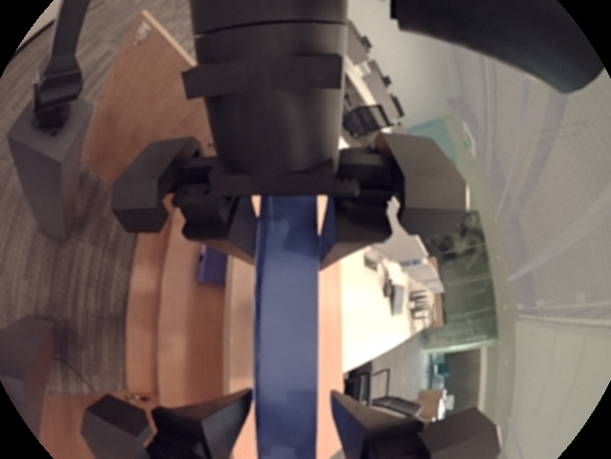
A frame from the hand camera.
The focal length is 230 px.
Seen from the camera, the spot at (309, 152) lies at a depth of 3.2 in.
The scene depth at the spot at (387, 259) is 69.6 in.
A string stretched from the blue folder located at (279, 371) to the spot at (387, 259) would measure 70.1 in.
The depth of the blue folder located at (279, 371) is 4.7 in.
The spot at (160, 122) sits 21.2 in from the camera.
From the viewpoint of this photo, the spot at (163, 106) is 19.4 in away.
By my estimate, the spot at (150, 17) is 11.6 in from the camera.
The camera is separated from the spot at (221, 182) by 3.4 in.
